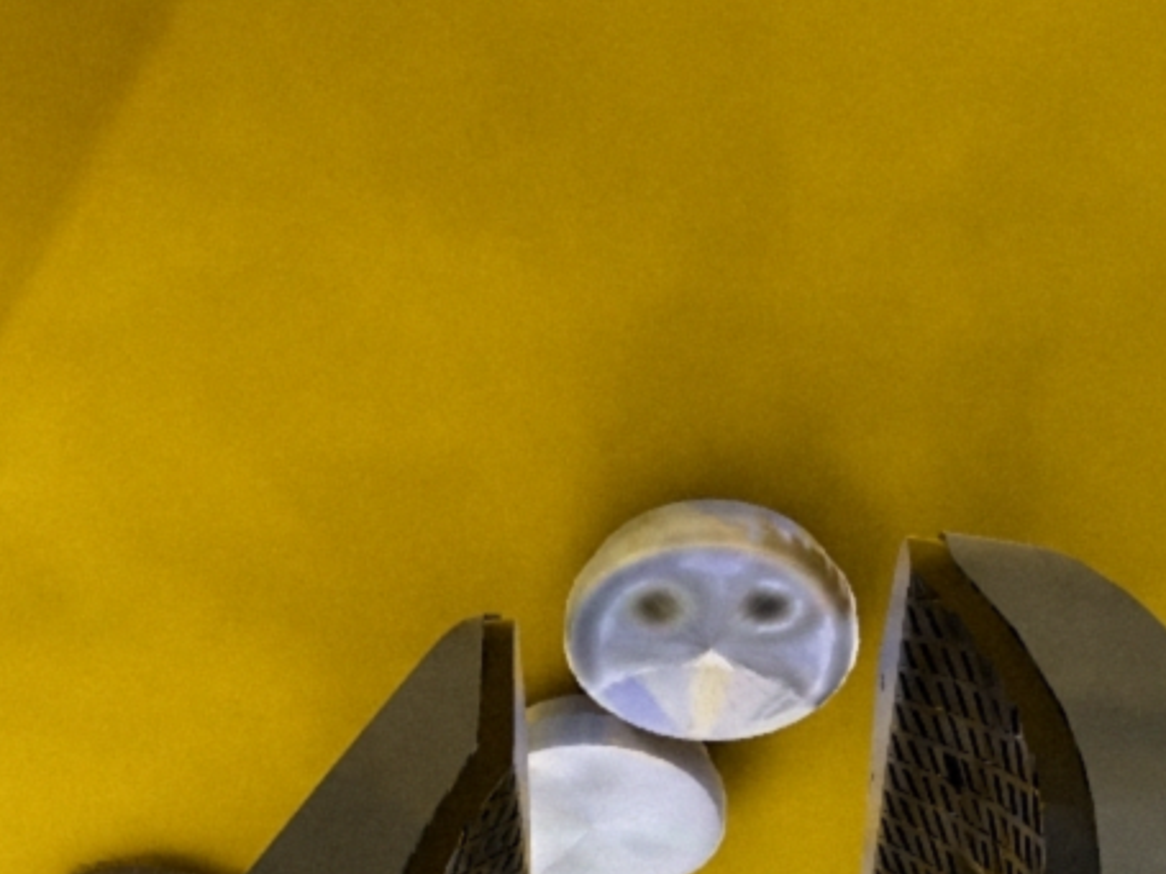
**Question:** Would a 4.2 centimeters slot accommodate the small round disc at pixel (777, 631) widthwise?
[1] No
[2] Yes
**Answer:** 2

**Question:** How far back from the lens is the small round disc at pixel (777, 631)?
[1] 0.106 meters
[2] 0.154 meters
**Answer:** 1

